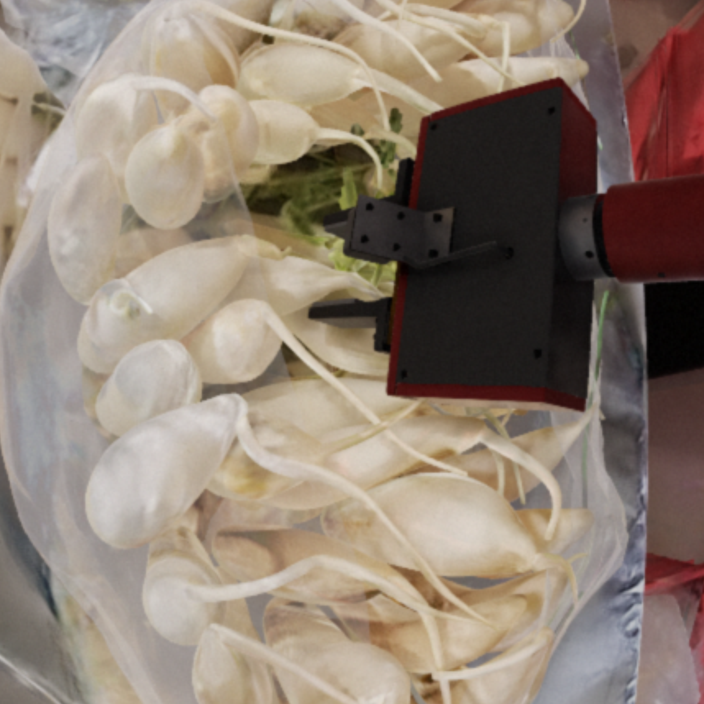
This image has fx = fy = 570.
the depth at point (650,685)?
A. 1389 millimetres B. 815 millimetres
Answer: B
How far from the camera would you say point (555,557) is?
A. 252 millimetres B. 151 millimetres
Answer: A
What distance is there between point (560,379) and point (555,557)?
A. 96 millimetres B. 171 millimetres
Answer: A
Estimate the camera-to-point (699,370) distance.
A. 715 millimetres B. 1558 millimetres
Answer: A
